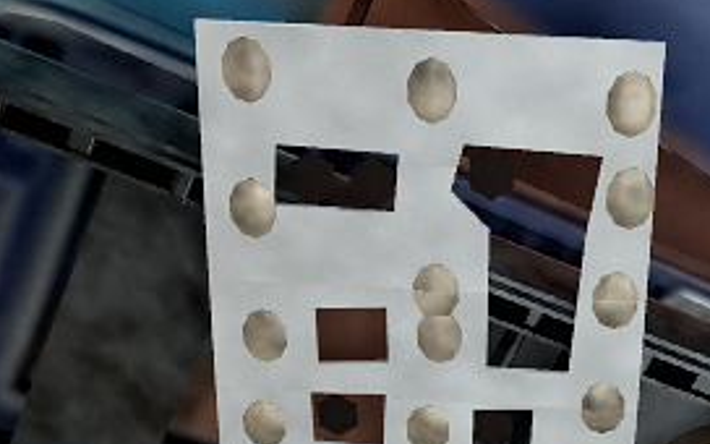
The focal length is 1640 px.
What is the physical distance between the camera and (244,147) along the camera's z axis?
117 millimetres

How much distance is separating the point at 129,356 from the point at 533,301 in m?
0.035

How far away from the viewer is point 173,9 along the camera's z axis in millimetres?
134

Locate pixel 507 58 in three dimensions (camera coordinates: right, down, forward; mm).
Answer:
(10, -11, 112)

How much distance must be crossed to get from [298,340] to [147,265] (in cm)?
1.5

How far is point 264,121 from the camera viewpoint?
0.380 feet

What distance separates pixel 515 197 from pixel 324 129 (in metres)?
0.025

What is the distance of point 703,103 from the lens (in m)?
0.127

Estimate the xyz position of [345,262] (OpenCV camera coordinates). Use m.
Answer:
(-0.001, 0.003, 0.121)

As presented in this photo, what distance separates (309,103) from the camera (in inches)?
4.52

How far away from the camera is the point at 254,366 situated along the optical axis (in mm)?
127

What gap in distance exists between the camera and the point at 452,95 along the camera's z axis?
11.3 cm

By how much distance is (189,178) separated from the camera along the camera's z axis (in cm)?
12.2

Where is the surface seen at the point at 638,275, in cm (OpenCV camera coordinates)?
(2.1, 0.4, 11.9)

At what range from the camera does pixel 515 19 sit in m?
0.125

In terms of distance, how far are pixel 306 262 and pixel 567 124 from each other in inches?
0.87
